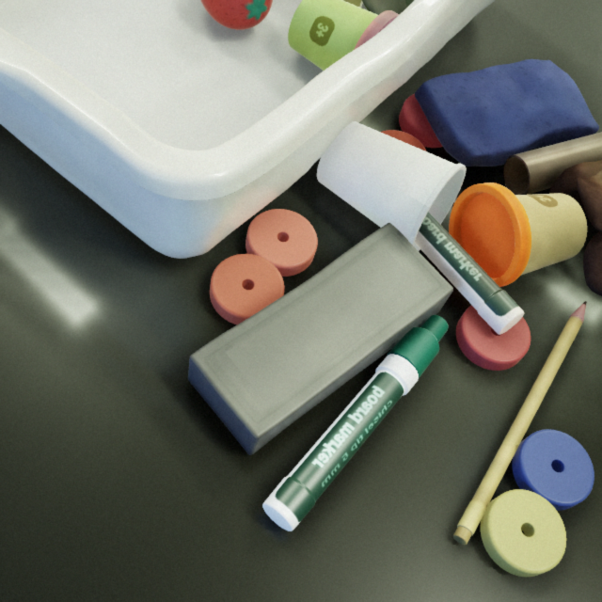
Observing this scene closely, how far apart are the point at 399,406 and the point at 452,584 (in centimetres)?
8.3

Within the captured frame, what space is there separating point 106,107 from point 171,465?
0.153 metres

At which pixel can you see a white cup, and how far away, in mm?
[418,181], 364 mm

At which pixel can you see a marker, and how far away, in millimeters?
[499,310], 361 millimeters

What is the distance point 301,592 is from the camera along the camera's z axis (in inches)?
12.07

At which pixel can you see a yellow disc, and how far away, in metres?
(520, 550), 0.320 metres

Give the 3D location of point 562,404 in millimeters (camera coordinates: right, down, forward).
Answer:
(132, 53, 372)

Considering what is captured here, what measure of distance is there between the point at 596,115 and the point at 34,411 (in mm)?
390

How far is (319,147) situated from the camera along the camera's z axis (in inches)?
14.16

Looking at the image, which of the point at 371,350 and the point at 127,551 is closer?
the point at 127,551

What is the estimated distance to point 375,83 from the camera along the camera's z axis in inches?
12.79

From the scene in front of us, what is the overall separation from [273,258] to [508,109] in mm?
175

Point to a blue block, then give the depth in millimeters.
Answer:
(492, 112), 426 millimeters

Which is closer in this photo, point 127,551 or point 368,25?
point 127,551

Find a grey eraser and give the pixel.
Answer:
(376,292)

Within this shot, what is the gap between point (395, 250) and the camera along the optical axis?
369mm

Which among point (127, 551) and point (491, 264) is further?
point (491, 264)

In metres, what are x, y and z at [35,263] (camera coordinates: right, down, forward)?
(-0.130, -0.018, 0.361)

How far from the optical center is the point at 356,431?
327 mm

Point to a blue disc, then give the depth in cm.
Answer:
(548, 469), 34.1 cm

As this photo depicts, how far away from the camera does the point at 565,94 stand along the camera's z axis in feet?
1.503

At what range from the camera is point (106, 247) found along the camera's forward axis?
0.372m

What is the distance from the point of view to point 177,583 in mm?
300
